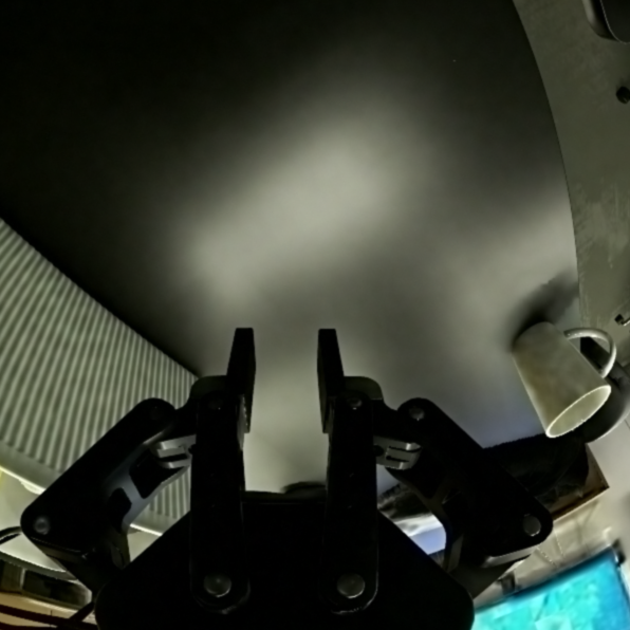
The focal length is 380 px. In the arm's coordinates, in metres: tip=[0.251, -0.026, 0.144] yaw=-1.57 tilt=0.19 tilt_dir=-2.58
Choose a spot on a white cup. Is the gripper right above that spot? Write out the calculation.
White cup: pixel (569, 384)
Going straight down, the gripper lands at: (267, 211)
Error right in the image ≈ 0.271 m
Error up in the image ≈ -0.132 m
Image right, in the arm's axes = (cos(yaw), sin(yaw)) = (cos(-1.57), sin(-1.57)) = (0.001, -1.000)
Image up, in the arm's axes = (-sin(yaw), cos(yaw)) = (1.000, 0.001)
Move = error right · image right + error up · image up = 0.271 · (0.001, -1.000) + (-0.132) · (1.000, 0.001) = (-0.132, -0.271) m
New position = tip + move = (0.251, -0.026) + (-0.132, -0.271) = (0.119, -0.297) m
Distance to move = √((-0.132)² + (-0.271)²) = 0.301 m
Lined up (within 0.02 m)? 0.301 ≥ 0.02, so no
